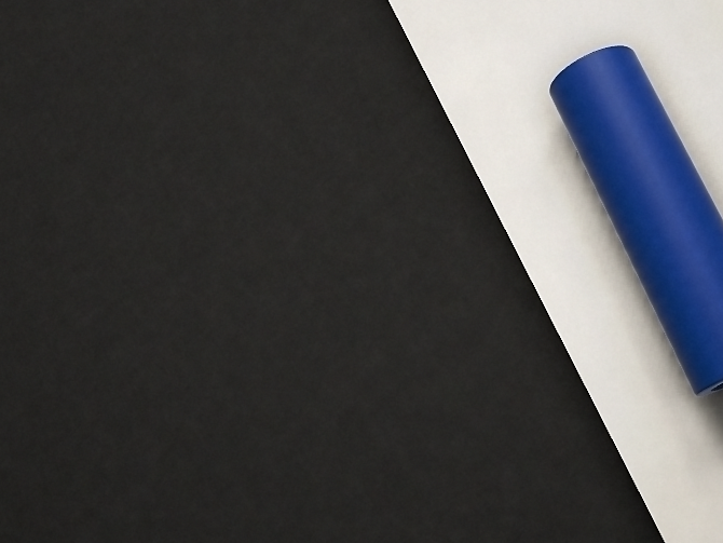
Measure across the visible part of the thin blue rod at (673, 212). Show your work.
True span ≈ 1.4 cm
Opposite edges: (620, 240), (709, 195)
Span in the image = √((709 - 620)² + (240 - 195)²) = 100 px
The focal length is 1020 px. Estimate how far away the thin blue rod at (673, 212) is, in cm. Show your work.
Depth = focal length · true span / span in the image = 1020 · 1.4 / 100 = 14.3 cm
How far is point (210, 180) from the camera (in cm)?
18.1
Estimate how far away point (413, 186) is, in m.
0.171
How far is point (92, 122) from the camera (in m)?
0.191
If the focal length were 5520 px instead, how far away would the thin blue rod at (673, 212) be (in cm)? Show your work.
Depth = focal length · true span / span in the image = 5520 · 1.4 / 100 = 77.3 cm
